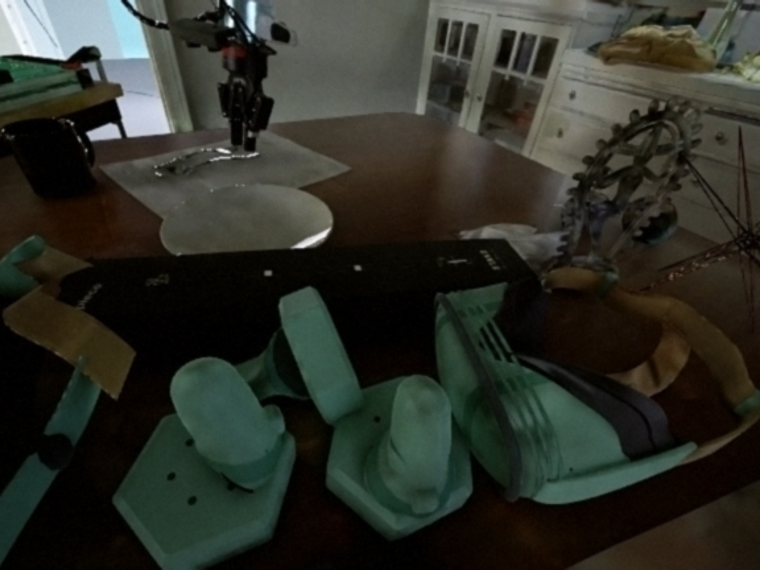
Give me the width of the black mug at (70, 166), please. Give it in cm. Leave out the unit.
11.7
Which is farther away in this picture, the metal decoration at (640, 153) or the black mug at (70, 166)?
black mug
